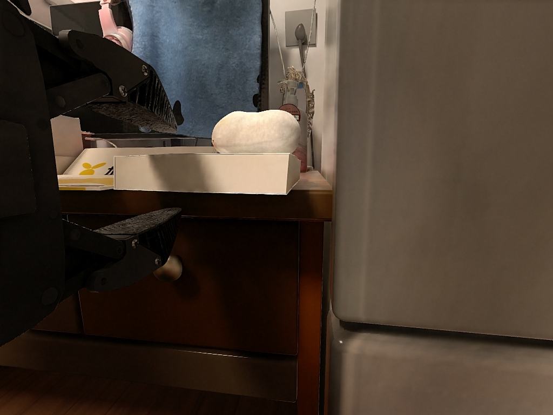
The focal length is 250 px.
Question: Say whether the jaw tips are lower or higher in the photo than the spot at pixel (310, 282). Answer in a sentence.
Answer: In the photo, the jaw tips appear higher than the spot at pixel (310, 282).

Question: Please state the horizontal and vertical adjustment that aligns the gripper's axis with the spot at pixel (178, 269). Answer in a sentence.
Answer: You'd move 0.009 m left and 0.086 m down.

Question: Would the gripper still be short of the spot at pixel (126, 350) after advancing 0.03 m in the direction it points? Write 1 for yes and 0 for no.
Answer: 1

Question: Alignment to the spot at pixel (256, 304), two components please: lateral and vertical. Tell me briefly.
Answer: 0.057 m right and 0.126 m down.

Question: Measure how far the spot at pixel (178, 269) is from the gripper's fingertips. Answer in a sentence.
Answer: The spot at pixel (178, 269) is 0.088 m away.

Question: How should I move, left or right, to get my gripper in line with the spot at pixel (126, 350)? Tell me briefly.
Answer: Looks like left.

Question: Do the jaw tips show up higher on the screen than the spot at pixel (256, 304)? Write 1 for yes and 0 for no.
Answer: 1.

